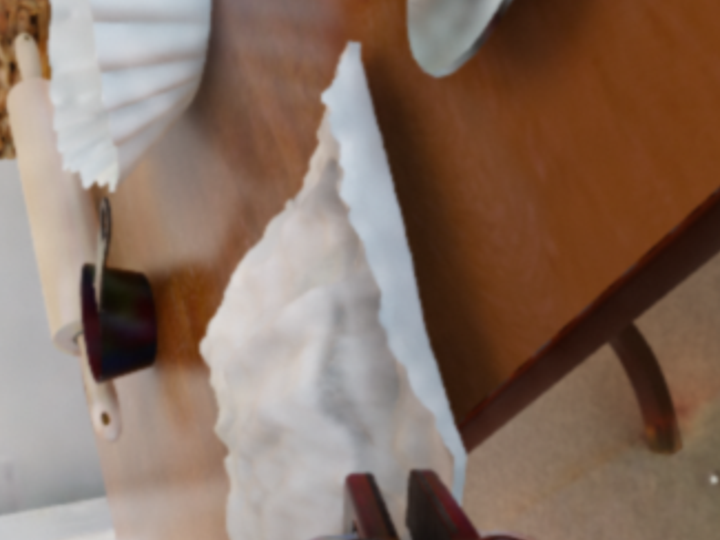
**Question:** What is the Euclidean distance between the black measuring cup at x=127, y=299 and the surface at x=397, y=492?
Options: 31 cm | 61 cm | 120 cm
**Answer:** 31 cm

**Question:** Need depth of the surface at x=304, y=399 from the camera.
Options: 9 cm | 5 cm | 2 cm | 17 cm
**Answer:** 17 cm

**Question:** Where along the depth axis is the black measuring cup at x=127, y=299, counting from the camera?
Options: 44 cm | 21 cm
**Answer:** 44 cm

